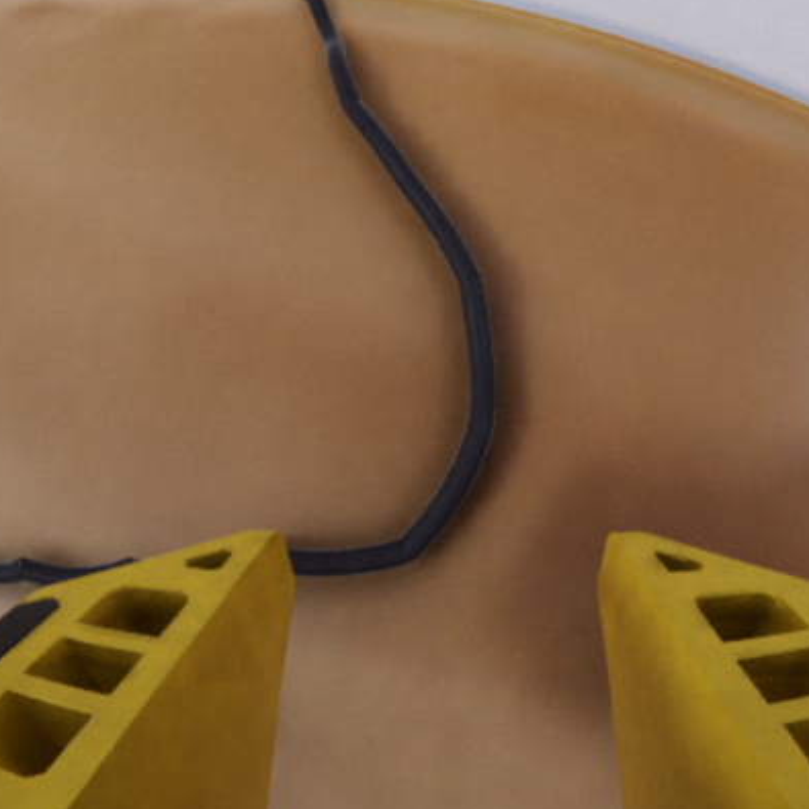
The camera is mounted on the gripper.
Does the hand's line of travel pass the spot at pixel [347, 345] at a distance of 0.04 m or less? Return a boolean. True
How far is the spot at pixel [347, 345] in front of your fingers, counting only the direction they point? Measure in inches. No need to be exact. Approx. 3 in.
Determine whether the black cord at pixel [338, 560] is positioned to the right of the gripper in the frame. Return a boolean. False
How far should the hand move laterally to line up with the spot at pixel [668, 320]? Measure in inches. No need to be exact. 2 in to the right to line up with the spot at pixel [668, 320].
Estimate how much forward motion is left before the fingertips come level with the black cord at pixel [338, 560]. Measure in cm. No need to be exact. 3 cm from the fingertips.
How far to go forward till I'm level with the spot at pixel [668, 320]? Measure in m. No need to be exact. 0.08 m more.
